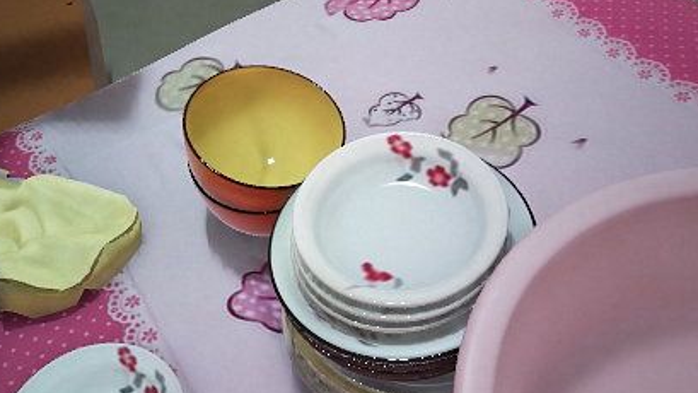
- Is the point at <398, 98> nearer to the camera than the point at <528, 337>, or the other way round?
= point at <528, 337>
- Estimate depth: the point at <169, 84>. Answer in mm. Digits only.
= 765
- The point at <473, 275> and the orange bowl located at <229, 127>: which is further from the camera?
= orange bowl located at <229, 127>
